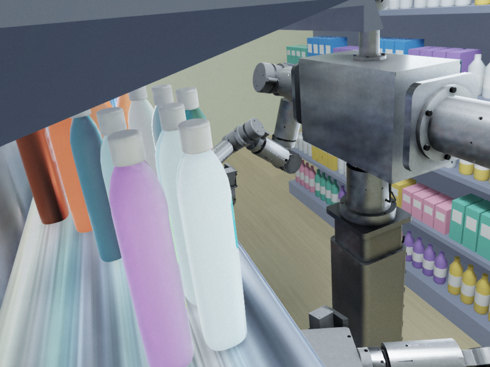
**Question:** Does a 0.07 m opening suffice to grasp the white bottle at pixel <222, 284> across its width?
Options: No | Yes
**Answer:** Yes

**Question:** Let me check the distance from the purple bottle at pixel <148, 231> to the white bottle at pixel <222, 284>.
Options: 0.084 m | 0.036 m | 0.055 m | 0.129 m
**Answer:** 0.084 m

